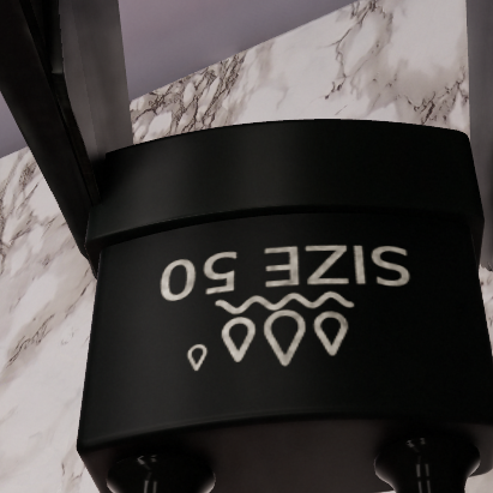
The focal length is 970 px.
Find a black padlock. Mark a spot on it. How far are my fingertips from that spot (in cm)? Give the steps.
Where the fingertips would meet: pixel (319, 338), depth: about 14.0 cm
Black padlock: pixel (211, 337), depth: about 12.2 cm
Ahead = object depth - fingertip depth = 12.2 - 14.0 = -1.8 cm
Right of the fingertips: about -1.3 cm
Down from the fingertips: about -0.3 cm
Straight-line distance = sqrt(ahead^2 + right^2 + down^2) = sqrt((-1.8)^2 + (-1.3)^2 + (-0.3)^2) = 2.2 cm
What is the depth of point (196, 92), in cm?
72.1
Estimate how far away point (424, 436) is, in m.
0.119
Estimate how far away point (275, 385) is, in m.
0.117
